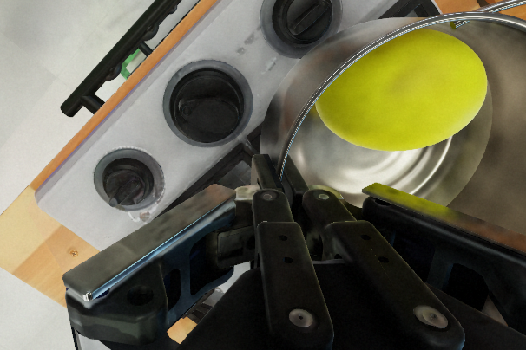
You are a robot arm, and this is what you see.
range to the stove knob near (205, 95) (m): 0.231
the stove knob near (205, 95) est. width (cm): 4.9
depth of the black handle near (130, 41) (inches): 11.9
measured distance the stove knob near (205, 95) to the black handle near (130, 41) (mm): 108
